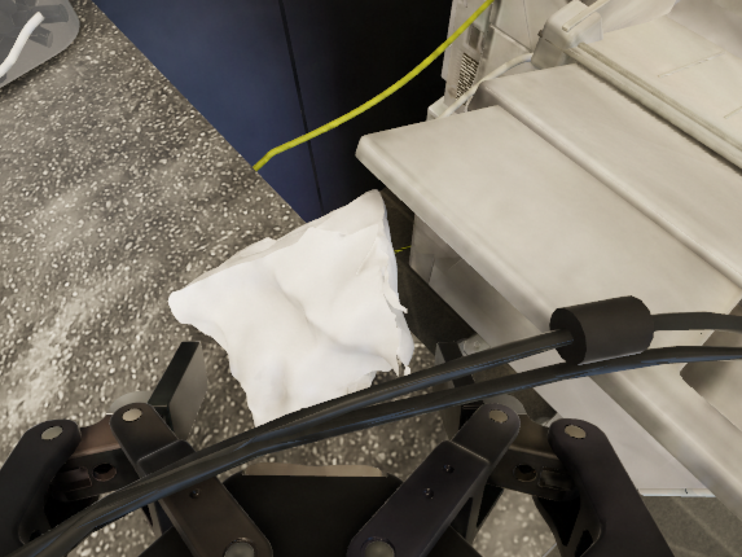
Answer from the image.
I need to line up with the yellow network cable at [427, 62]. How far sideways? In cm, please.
9.4 centimeters right
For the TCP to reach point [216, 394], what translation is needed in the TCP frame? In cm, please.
5.0 centimeters left, 4.1 centimeters down and 2.2 centimeters forward
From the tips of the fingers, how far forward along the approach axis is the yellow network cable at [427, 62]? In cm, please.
33.3 centimeters
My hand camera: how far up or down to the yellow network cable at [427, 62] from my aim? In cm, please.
9.8 centimeters up
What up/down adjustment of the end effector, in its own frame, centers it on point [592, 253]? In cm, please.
3.5 centimeters up
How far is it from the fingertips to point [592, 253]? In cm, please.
10.8 centimeters
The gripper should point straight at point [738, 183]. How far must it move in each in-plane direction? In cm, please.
21.4 centimeters right and 4.3 centimeters up
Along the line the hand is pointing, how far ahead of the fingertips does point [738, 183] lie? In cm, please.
8.7 centimeters
